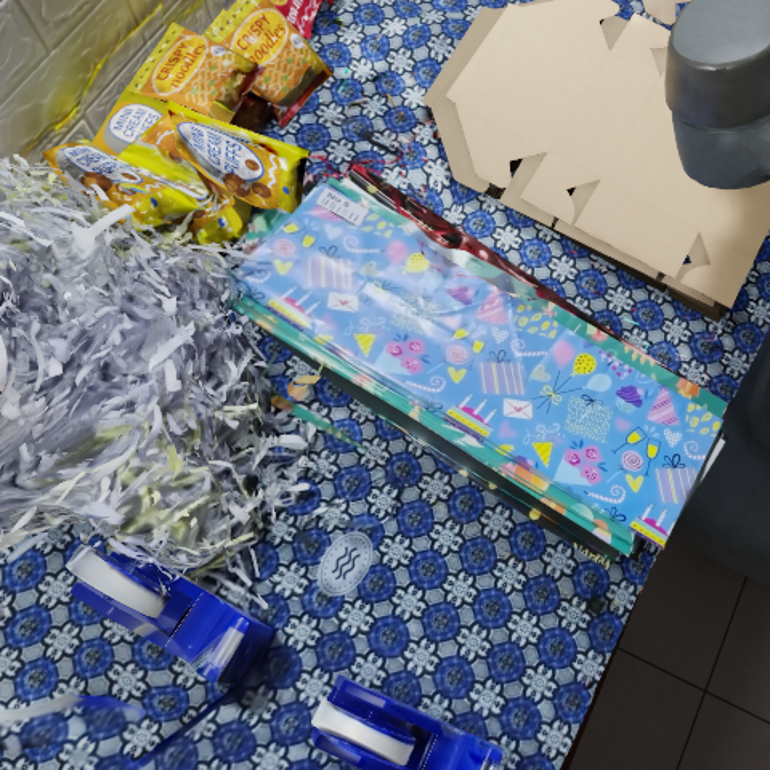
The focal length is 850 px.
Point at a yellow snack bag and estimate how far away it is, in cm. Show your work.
Location: (255, 180)
Endpoints: (176, 140), (302, 185)
Apparent size = √((302 − 176)² + (185 − 140)²) = 134 px
Physical size ≈ 14.5 cm
Distance = focal length × physical size / apparent size = 850 × 14.5 / 134 = 92.0 cm
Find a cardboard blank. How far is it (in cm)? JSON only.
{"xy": [446, 113], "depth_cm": 102.2}
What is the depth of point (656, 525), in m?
0.863
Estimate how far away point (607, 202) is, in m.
1.004
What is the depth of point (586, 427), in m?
0.899
